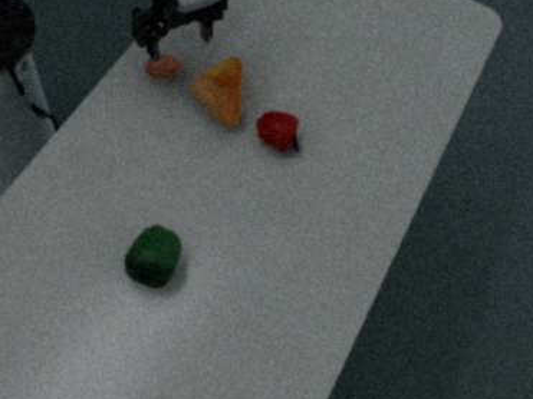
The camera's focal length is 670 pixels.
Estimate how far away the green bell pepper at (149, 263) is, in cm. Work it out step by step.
Actual size: about 8.9 cm
Edge pixels: (140, 283), (167, 229)
Size in pixels = sqrt((167 - 140)^2 + (283 - 229)^2) = 60 px
Distance from the camera = focal length * actual size / size in pixels = 670 * 8.9 / 60 = 99.4 cm
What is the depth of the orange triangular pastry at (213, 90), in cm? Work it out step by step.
Actual size: about 8.7 cm
Edge pixels: (191, 89), (241, 92)
Size in pixels = sqrt((241 - 191)^2 + (92 - 89)^2) = 50 px
Distance from the camera = focal length * actual size / size in pixels = 670 * 8.7 / 50 = 116.6 cm
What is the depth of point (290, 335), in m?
1.038
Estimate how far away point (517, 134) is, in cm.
237.2
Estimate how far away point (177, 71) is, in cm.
120.0
